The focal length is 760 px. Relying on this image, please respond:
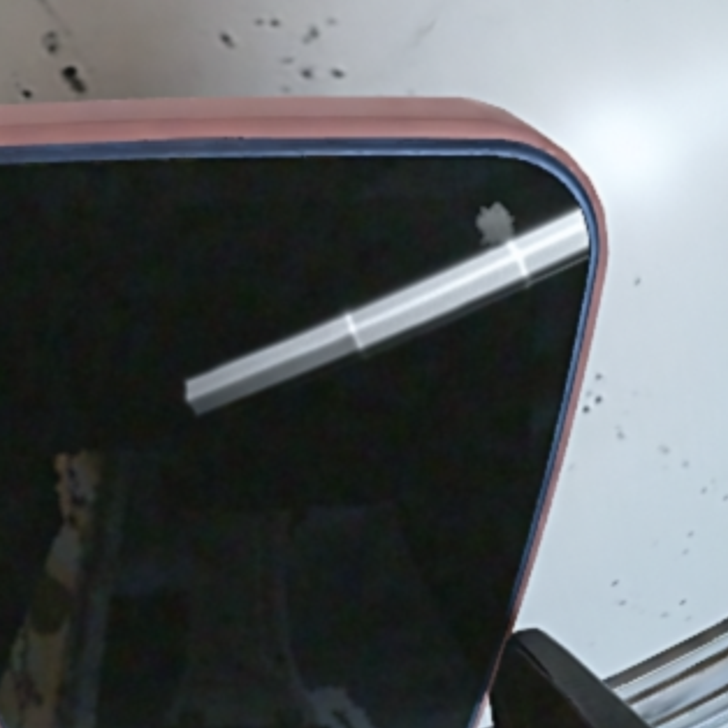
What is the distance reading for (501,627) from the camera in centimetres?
9.6

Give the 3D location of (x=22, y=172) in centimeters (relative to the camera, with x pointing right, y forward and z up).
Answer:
(-2.8, 5.6, 1.5)

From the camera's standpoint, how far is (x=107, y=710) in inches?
3.76

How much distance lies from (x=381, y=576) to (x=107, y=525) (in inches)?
1.24

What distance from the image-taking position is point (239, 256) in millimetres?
63

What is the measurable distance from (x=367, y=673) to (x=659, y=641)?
6.64 inches

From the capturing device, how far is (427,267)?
0.218 feet

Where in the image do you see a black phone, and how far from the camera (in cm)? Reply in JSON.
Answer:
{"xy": [284, 576], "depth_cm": 8.4}

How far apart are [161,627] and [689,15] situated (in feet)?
0.435

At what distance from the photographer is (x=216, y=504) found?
77 millimetres

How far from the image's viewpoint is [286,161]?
5.9 centimetres

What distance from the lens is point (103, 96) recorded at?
0.374 feet

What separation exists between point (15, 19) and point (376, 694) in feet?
0.382

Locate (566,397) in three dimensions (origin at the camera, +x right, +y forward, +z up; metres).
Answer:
(0.021, 0.077, -0.004)

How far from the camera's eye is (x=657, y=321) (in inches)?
6.20
